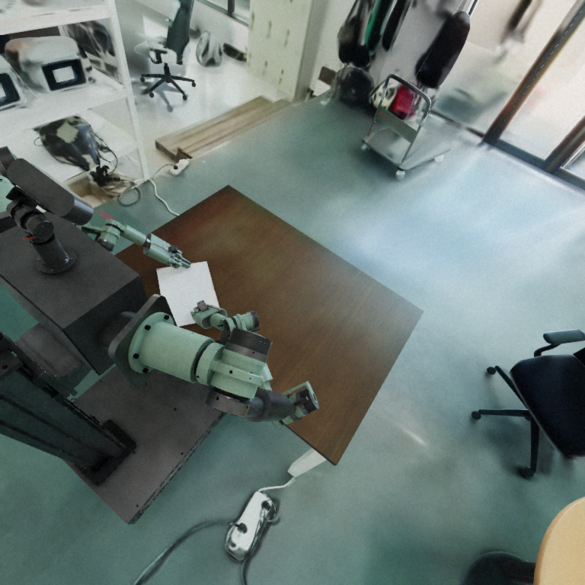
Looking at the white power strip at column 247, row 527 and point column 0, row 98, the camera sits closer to the white power strip at column 247, row 527.
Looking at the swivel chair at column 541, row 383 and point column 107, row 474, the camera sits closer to point column 107, row 474.
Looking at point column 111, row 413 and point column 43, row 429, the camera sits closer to point column 43, row 429.
